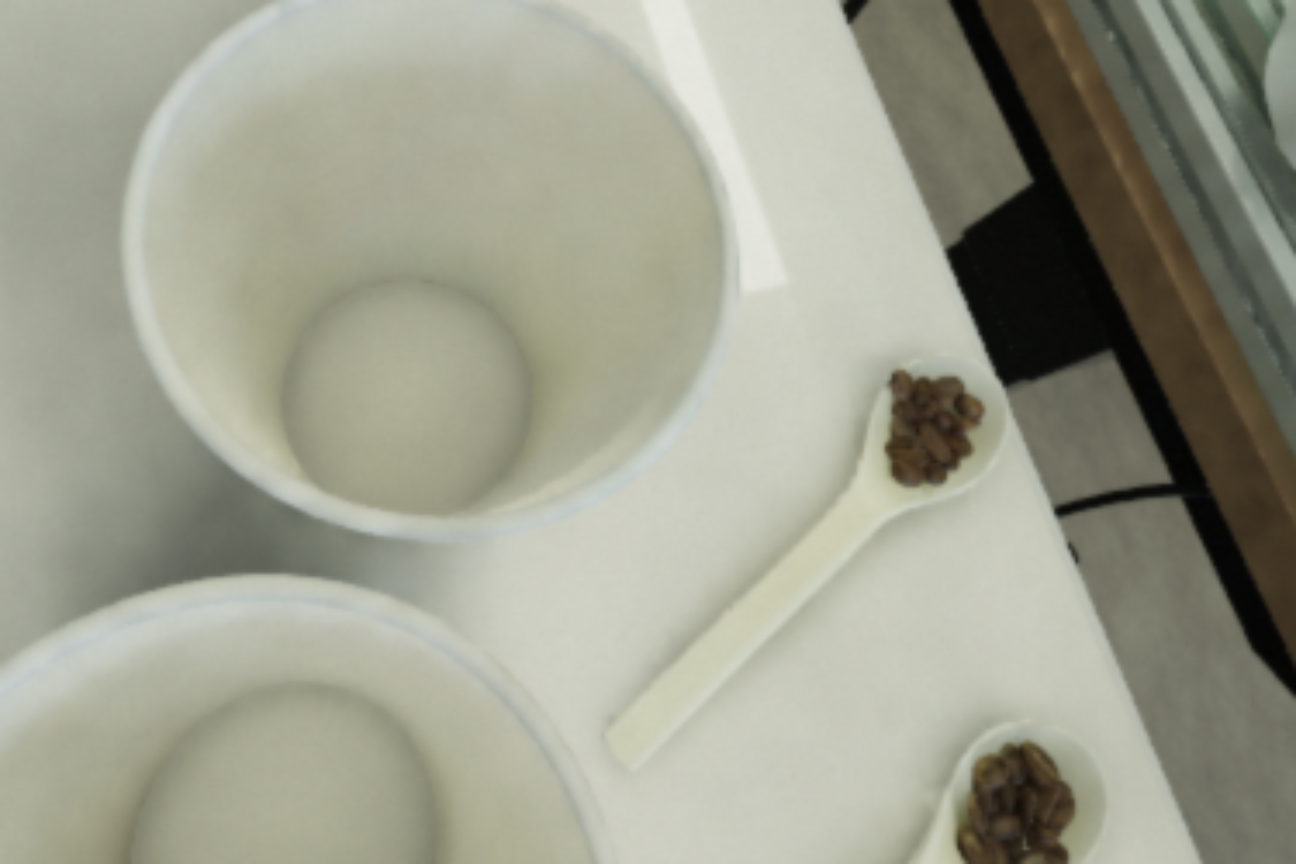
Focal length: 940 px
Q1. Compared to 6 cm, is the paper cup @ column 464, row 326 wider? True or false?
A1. True.

